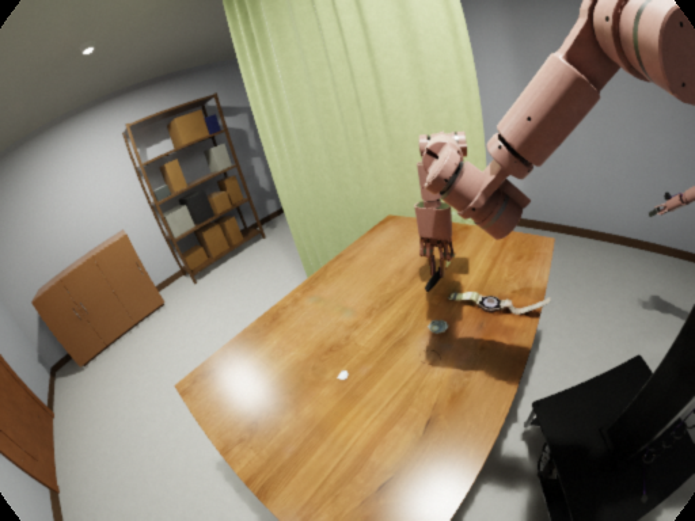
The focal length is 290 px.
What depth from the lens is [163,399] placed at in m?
1.479

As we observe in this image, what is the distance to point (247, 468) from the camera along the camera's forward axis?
42.0cm

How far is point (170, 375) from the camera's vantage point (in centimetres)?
167.1

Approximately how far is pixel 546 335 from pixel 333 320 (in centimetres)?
128.2

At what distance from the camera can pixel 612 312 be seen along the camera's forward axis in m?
1.210

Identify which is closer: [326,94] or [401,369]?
[401,369]

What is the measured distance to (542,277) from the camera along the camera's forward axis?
2.203ft

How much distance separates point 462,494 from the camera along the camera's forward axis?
313mm

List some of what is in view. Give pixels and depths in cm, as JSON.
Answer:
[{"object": "white strap watch", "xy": [494, 305], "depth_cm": 62.0}]

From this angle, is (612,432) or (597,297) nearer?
(612,432)

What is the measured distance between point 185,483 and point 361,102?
1.943 m

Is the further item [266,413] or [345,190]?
[345,190]

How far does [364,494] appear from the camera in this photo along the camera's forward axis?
0.354 metres

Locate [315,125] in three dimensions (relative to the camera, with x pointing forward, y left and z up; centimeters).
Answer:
(126.2, 15.2, 64.2)

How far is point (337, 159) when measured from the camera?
4.161 feet

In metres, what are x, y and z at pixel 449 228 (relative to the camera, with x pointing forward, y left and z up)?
(0.646, -0.241, 0.075)

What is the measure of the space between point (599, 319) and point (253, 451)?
1840 millimetres

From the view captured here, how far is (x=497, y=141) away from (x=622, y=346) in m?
1.630
